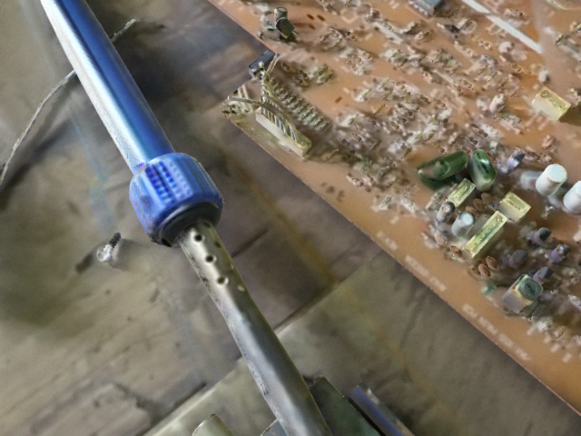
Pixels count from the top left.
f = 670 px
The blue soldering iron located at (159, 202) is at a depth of 19.4 centimeters.
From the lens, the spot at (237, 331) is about 18.3 centimeters away.
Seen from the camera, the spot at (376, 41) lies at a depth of 24.4 centimeters.
